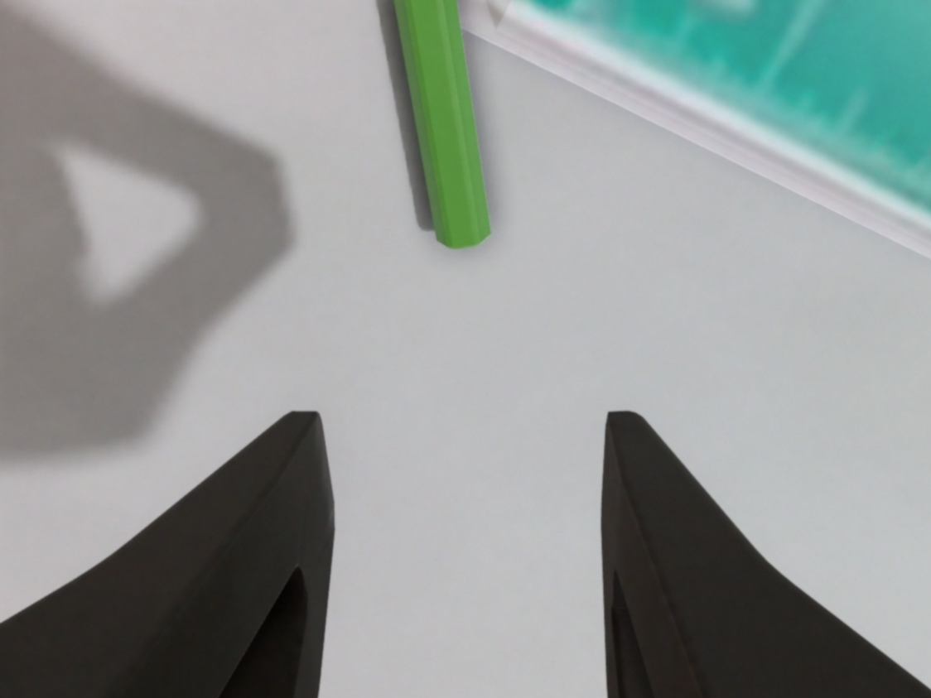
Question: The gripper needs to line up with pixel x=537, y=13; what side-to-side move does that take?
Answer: right by 0.7 cm

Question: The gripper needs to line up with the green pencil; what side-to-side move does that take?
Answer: left by 0.7 cm

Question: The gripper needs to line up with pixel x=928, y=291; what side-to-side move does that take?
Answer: right by 6.7 cm

